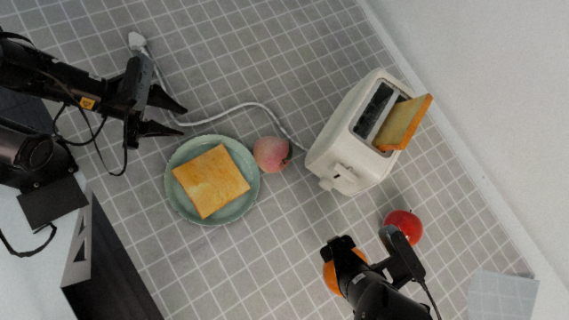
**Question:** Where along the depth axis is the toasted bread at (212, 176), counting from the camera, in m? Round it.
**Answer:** 0.61

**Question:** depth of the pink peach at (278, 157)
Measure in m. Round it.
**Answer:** 0.60

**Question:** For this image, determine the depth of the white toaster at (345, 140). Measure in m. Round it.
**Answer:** 0.54

